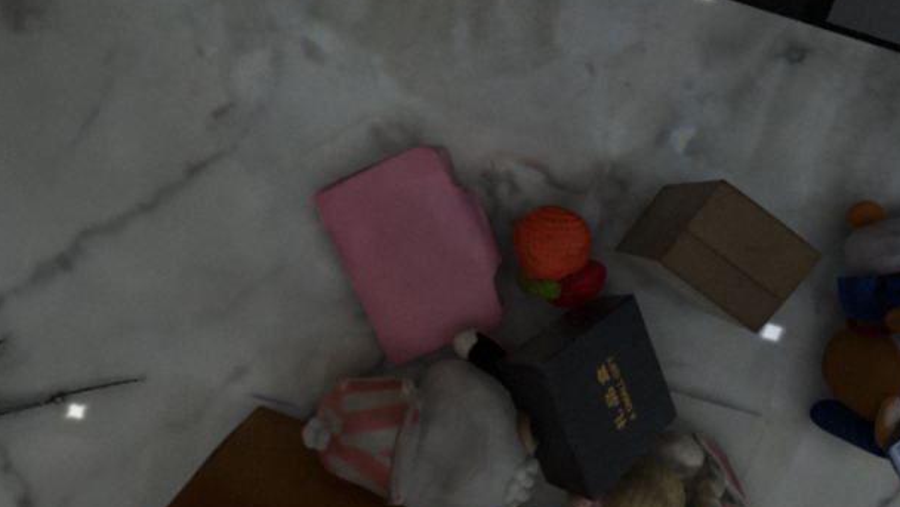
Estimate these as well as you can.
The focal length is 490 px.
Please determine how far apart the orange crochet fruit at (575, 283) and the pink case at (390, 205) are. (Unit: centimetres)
About 9.9 centimetres.
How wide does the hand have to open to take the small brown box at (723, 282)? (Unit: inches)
It measures about 3.1 inches.
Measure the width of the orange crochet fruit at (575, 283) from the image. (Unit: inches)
About 1.6 inches, judging by the image.
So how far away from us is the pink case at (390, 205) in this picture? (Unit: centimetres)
Somewhere near 24.0 centimetres.
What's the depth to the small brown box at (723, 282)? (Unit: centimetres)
Around 21.1 centimetres.
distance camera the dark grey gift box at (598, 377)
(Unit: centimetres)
It's 22.8 centimetres away.
